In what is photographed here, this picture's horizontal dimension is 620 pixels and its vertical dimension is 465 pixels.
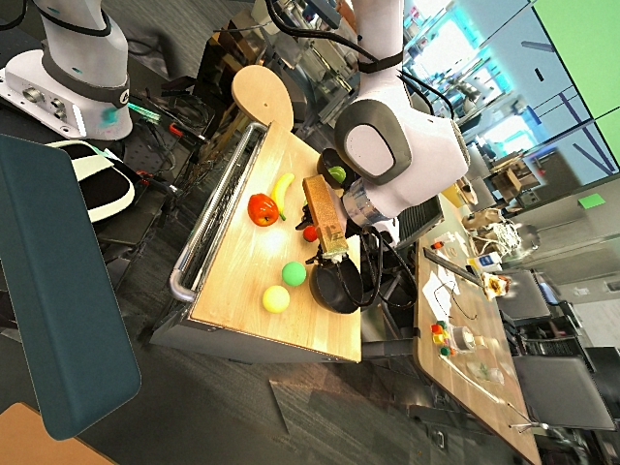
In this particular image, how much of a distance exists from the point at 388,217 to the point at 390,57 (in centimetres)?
22.7

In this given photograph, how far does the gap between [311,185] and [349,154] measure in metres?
0.088

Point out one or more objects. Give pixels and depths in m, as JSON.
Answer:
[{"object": "red apple", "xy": [262, 217], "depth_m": 0.537}, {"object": "yellow ball", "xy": [280, 299], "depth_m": 0.473}, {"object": "green ball", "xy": [291, 270], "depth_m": 0.529}, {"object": "yellow banana", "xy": [278, 195], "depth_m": 0.628}]

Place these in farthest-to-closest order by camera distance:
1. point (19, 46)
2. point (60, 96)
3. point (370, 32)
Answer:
1. point (19, 46)
2. point (60, 96)
3. point (370, 32)

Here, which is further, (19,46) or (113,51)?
(19,46)

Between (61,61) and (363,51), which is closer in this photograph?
(363,51)

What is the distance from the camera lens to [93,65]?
410mm

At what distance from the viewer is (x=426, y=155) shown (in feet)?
0.909

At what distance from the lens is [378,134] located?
26.8 centimetres

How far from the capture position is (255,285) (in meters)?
0.513

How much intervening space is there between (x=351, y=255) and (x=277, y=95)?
880 mm

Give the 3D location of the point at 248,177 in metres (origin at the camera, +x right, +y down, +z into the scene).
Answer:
(-0.178, -0.158, 0.648)

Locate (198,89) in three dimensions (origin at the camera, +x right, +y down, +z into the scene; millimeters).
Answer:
(-699, -893, 1401)

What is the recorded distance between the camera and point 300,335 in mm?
531

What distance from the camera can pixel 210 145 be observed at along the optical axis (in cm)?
114.8

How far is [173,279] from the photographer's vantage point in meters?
0.438

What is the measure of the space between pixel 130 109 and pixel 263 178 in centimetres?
39.2

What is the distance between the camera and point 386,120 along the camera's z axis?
0.865 ft
